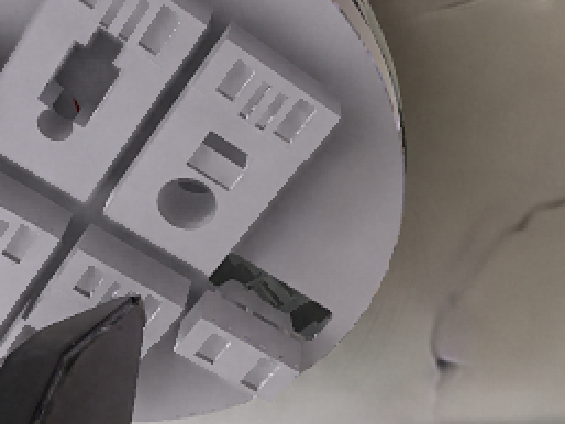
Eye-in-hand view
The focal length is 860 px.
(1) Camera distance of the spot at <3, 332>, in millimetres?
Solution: 165 mm.
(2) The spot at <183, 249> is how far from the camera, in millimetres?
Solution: That's 145 mm.
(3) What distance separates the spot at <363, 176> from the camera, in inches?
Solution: Maybe 5.7 in.
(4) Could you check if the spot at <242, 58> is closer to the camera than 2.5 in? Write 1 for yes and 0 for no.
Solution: 0
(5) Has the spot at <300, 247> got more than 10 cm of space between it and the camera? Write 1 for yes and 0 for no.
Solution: 1
